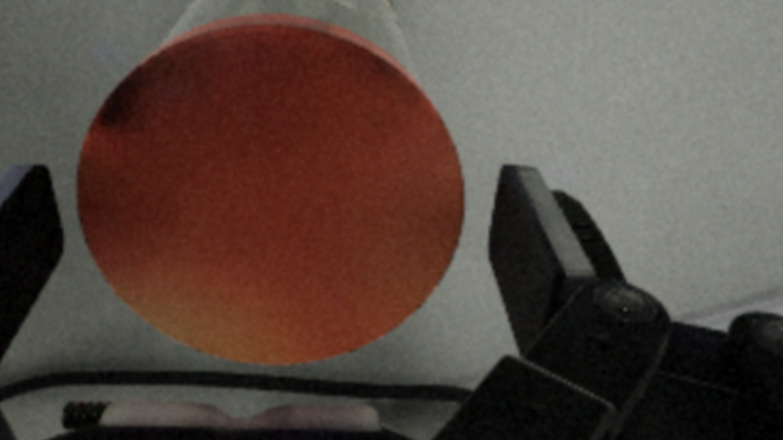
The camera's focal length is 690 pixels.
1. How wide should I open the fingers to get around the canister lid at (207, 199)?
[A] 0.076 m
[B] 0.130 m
[A]
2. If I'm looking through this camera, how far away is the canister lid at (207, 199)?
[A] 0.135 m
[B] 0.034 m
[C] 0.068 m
[A]
